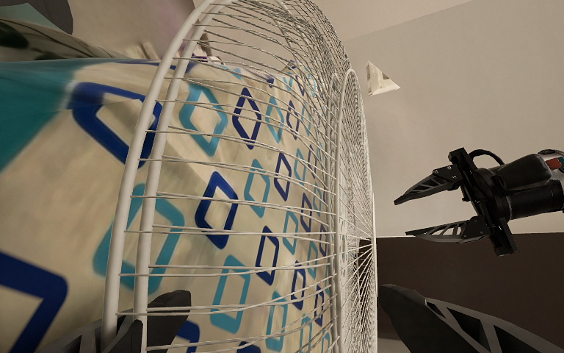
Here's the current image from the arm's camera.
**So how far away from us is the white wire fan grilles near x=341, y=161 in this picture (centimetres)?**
Close to 30.4 centimetres.

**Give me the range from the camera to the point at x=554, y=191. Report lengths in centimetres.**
31.0 centimetres from the camera.

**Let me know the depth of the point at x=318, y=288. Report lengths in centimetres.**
The camera is 40.8 centimetres from the point at x=318, y=288.

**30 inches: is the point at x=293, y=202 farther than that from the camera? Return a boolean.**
false

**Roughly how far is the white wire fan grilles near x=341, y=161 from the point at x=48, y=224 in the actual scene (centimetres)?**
About 25.7 centimetres, straight-line.

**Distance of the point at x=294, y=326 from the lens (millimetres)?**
Estimated at 313 millimetres.

